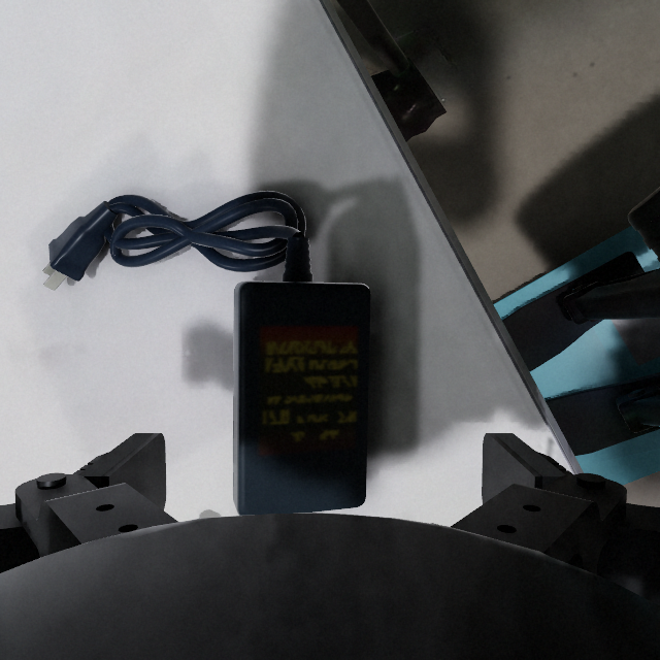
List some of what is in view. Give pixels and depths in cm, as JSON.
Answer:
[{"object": "black power cord", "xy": [296, 414], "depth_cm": 20.5}]

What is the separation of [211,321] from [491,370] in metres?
0.13

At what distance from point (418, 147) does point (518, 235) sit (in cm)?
23.6

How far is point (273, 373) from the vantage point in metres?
0.20

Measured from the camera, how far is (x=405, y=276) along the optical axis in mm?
223

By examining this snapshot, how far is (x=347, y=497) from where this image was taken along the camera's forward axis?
214mm

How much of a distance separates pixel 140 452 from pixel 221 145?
0.557ft

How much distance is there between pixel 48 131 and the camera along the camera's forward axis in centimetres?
29.8

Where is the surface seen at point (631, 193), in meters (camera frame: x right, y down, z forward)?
(0.466, -0.211, 0.846)

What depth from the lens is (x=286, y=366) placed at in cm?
20.3

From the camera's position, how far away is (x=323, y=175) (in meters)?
0.23

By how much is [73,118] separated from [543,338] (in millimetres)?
735

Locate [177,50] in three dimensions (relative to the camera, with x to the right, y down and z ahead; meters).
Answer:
(-0.072, -0.133, 0.260)

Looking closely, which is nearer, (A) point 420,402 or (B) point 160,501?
(B) point 160,501

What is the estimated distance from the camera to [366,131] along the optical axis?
0.23 m

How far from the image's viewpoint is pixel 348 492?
0.21 m

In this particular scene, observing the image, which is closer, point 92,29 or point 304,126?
point 304,126
